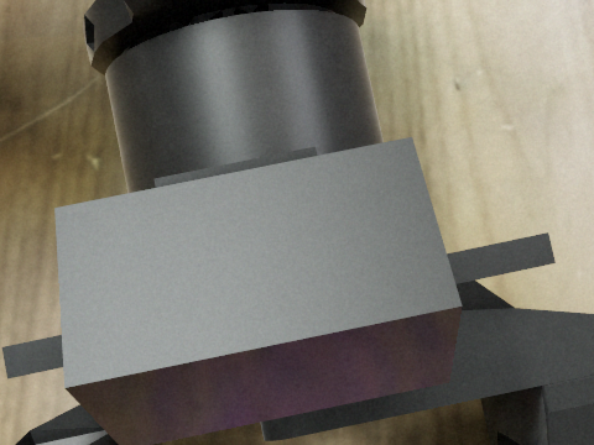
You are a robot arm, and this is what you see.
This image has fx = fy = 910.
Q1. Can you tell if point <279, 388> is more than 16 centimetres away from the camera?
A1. No

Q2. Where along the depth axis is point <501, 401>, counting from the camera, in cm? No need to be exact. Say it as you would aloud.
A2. Twenty centimetres

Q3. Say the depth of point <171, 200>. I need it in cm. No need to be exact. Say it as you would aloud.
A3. Ten centimetres

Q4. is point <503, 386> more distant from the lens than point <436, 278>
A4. Yes

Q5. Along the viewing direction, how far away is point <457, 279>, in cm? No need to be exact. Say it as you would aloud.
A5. Seventeen centimetres

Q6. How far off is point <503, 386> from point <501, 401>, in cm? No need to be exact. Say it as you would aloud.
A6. Four centimetres

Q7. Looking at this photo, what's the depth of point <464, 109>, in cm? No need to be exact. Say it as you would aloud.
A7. Twenty-nine centimetres

